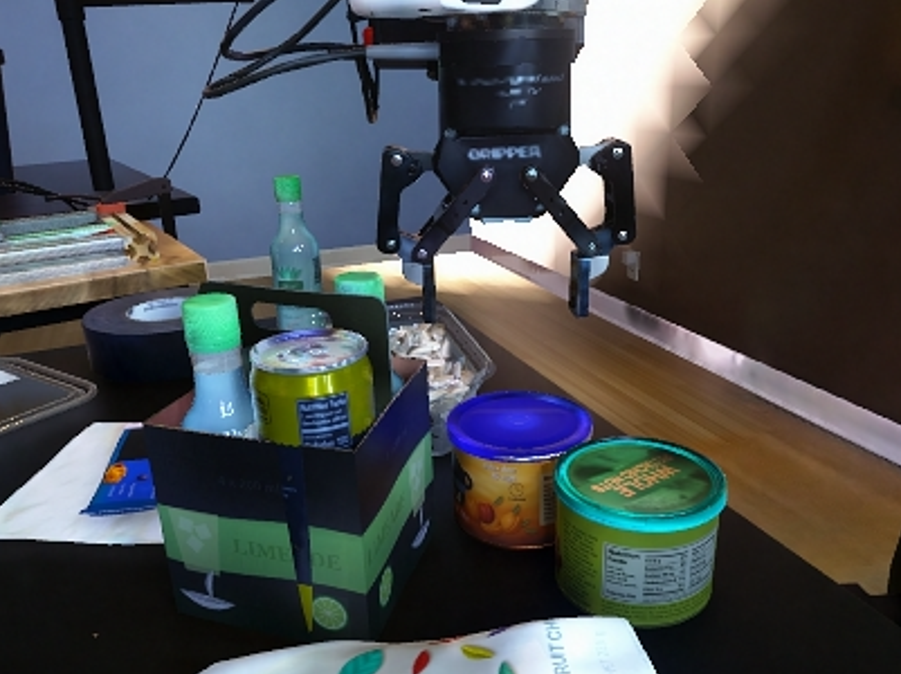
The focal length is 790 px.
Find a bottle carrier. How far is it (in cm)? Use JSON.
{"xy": [246, 533], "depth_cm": 38.2}
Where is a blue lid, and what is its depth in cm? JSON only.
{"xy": [562, 425], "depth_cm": 47.1}
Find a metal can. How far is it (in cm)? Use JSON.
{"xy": [288, 412], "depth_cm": 34.7}
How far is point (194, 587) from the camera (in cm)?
40.7
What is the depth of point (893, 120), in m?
1.966
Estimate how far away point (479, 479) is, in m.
0.456
